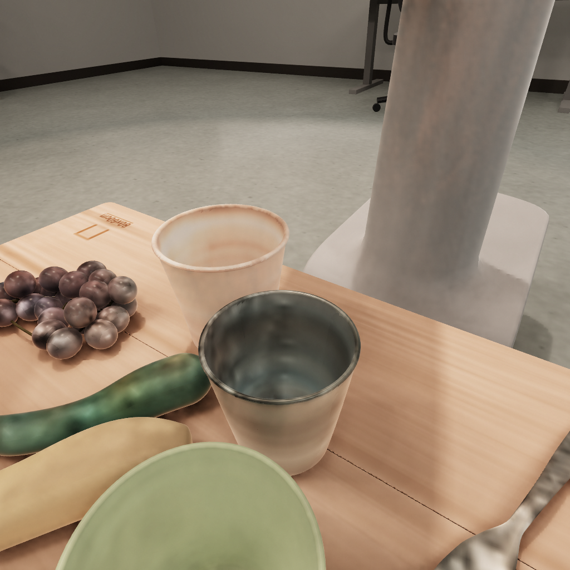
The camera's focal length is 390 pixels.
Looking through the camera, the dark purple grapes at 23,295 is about 32.4 centimetres away.
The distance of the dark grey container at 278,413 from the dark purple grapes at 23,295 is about 26.8 centimetres.
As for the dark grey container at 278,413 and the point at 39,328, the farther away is the point at 39,328.
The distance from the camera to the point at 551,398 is 25.8 centimetres.
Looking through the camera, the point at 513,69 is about 41.8 centimetres away.
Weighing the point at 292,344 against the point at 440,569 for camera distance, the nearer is the point at 440,569.
